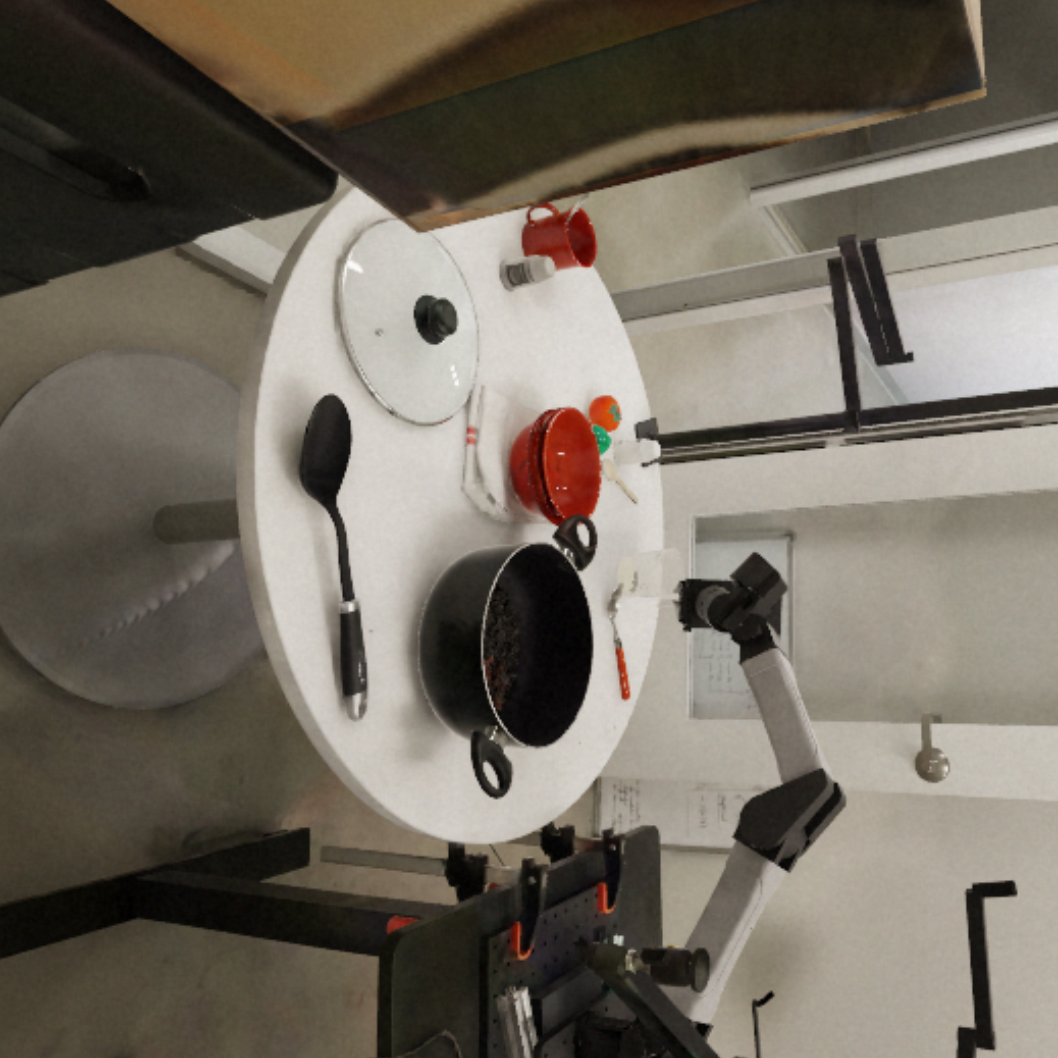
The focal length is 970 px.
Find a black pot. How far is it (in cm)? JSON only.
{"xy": [543, 573], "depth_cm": 126.7}
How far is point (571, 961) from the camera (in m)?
1.214
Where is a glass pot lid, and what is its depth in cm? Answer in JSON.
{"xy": [388, 329], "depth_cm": 108.4}
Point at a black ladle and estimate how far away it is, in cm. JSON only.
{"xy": [316, 471], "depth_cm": 99.8}
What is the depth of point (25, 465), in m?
1.436
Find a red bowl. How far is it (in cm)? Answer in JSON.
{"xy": [571, 465], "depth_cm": 138.9}
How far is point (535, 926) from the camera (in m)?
1.104
